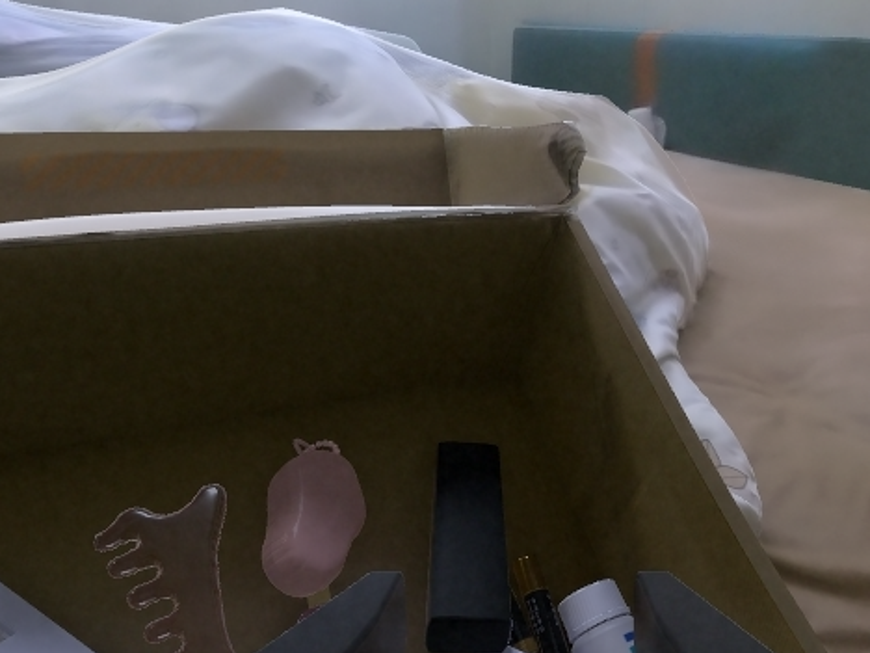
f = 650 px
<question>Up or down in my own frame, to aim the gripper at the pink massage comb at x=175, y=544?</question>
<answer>down</answer>
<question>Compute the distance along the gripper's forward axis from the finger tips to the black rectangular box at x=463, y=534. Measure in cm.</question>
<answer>13.4</answer>
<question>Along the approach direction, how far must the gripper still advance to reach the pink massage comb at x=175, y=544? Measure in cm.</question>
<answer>13.3</answer>
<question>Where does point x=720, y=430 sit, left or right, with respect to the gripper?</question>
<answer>right</answer>
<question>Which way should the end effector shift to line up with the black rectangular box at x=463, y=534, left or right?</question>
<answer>left</answer>
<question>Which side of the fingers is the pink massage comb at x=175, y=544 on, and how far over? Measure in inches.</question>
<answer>left 4.9</answer>
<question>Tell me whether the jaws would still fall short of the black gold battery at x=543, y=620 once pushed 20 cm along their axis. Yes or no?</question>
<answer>No</answer>
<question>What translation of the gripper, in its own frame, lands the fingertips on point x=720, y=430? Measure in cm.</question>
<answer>right 10.4, then down 7.0, then forward 26.3</answer>
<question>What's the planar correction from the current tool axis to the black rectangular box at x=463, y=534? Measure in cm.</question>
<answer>left 2.3, then down 6.2</answer>
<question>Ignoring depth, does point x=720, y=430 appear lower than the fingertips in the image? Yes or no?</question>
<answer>No</answer>
